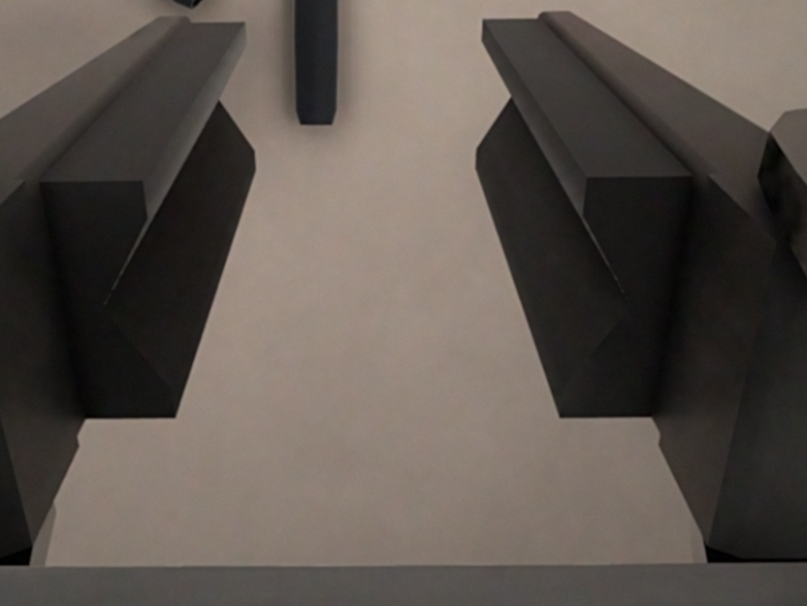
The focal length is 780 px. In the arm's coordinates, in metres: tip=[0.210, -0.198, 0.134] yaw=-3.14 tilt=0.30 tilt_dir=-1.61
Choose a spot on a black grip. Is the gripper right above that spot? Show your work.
Black grip: at (312, 62)
Where the gripper would land: (360, 95)
Gap right in the picture ≈ -0.011 m
Gap up in the picture ≈ 0.008 m
Picture right, in the arm's axes = (cos(yaw), sin(yaw)) = (cos(-3.14), sin(-3.14)) = (-1.000, -0.002)
Picture up, in the arm's axes = (-sin(yaw), cos(yaw)) = (0.002, -1.000)
Move = gap right * picture right + gap up * picture up = -0.011 * (-1.000, -0.002) + 0.008 * (0.002, -1.000) = (0.011, -0.008) m
New position = tip + move = (0.210, -0.198) + (0.011, -0.008) = (0.221, -0.206) m
Distance to move = sqrt(0.011^2 + (-0.008)^2) = 0.014 m
Lined up (within 0.02 m)? 0.014 < 0.02, so yes
